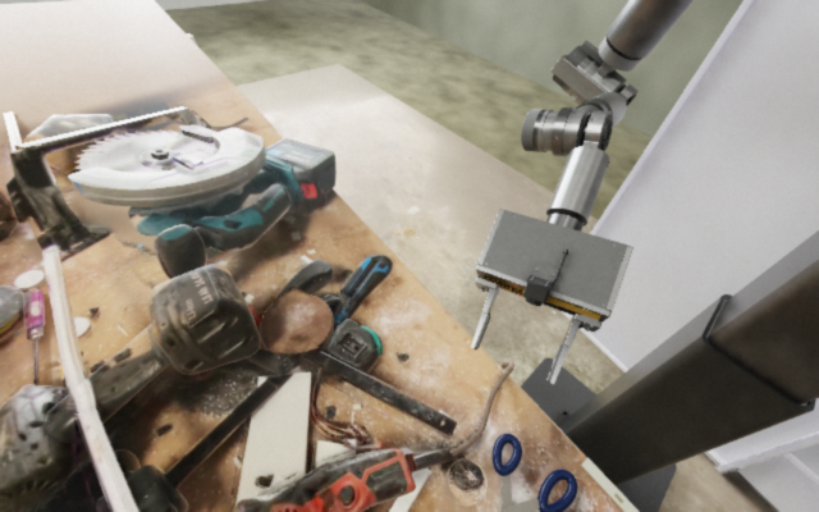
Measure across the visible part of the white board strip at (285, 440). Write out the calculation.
Actual span ≈ 6.1 cm
Endpoints: (248, 434), (307, 445)
Apparent span = √((307 - 248)² + (445 - 434)²) = 60 px
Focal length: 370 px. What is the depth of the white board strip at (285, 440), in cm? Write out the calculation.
Depth = focal length · actual span / apparent span = 370 · 6.1 / 60 = 37.6 cm
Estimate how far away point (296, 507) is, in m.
0.302
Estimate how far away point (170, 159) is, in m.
0.472
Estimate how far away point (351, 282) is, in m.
0.525
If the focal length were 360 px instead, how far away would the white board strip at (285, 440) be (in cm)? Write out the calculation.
Depth = focal length · actual span / apparent span = 360 · 6.1 / 60 = 36.6 cm
